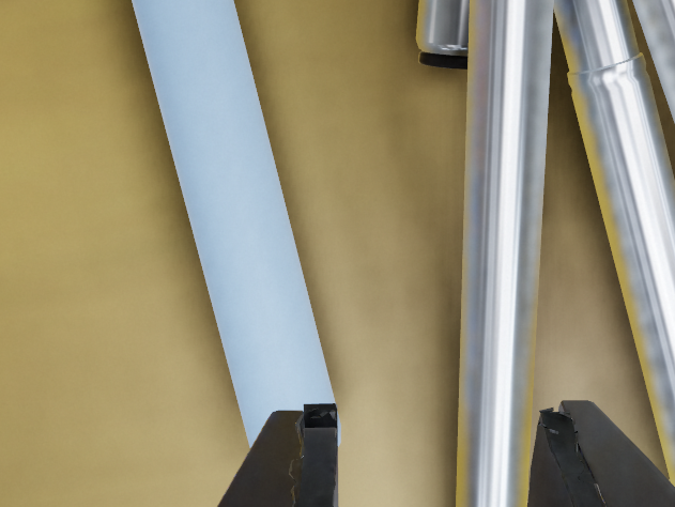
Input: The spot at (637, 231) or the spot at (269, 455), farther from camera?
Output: The spot at (637, 231) is farther.
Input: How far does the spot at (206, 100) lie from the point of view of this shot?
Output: I'd estimate 166mm.
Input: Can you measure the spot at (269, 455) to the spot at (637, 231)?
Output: Roughly 78mm.
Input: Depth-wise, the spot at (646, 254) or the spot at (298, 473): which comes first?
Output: The spot at (298, 473) is closer to the camera.
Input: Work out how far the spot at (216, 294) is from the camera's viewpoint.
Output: Roughly 172mm.
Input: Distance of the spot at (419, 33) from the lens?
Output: Roughly 167mm.
